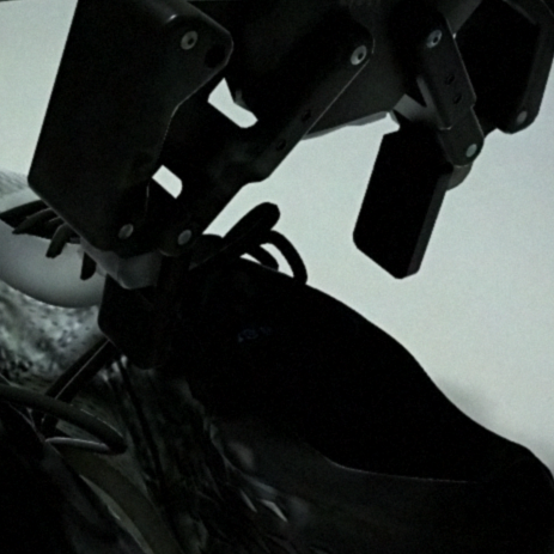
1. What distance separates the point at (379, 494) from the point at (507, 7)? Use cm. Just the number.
14.2
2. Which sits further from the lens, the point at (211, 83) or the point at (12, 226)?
point at (12, 226)
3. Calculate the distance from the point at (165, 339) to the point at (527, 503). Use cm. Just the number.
9.4
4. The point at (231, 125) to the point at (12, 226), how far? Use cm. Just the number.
14.0
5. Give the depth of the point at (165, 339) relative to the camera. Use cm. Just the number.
38.8
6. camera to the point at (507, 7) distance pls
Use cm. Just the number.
43.4
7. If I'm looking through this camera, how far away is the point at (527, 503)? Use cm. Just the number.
36.4
